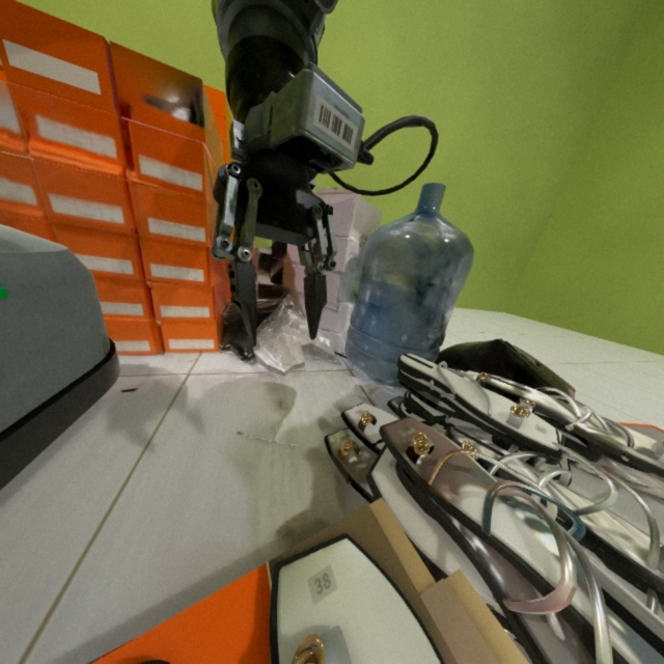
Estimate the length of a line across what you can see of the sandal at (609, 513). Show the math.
Physical size ≈ 6.9 cm
Edges: (590, 541), (629, 487)
Size in the image = √((629 - 590)² + (541 - 487)²) = 67 px
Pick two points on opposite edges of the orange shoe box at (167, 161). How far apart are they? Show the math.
Physical size ≈ 9.9 cm
Edges: (160, 188), (176, 135)
Size in the image = √((176 - 160)² + (188 - 135)²) = 55 px
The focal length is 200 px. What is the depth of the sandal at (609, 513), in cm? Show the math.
Distance = focal length × physical size / size in the image = 200 × 6.9 / 67 = 20.6 cm
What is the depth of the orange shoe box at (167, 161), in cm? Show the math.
Distance = focal length × physical size / size in the image = 200 × 9.9 / 55 = 36.0 cm
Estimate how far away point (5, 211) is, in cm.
33.5
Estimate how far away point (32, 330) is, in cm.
19.7
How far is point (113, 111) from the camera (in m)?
0.329
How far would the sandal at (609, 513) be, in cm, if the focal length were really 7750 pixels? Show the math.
Distance = focal length × physical size / size in the image = 7750 × 6.9 / 67 = 798.1 cm
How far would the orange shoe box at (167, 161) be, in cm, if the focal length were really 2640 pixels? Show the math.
Distance = focal length × physical size / size in the image = 2640 × 9.9 / 55 = 475.2 cm
